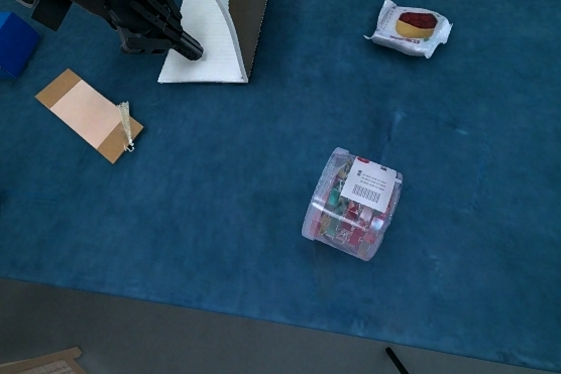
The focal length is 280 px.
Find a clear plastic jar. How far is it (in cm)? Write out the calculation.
Pixel: (352, 204)
Endpoints: (342, 250), (377, 164)
Span in pixels = sqrt((377 - 342)**2 + (250 - 164)**2) = 93 px
True span ~ 9.0 cm
Depth = focal length * true span / span in pixels = 280 * 9.0 / 93 = 27.1 cm
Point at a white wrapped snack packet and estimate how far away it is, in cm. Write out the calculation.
Pixel: (430, 28)
Endpoints: (378, 18), (446, 42)
Span in pixels = sqrt((446 - 378)**2 + (42 - 18)**2) = 72 px
True span ~ 10.5 cm
Depth = focal length * true span / span in pixels = 280 * 10.5 / 72 = 40.8 cm
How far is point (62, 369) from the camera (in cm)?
90.9
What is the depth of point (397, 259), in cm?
31.8
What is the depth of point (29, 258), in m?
0.362
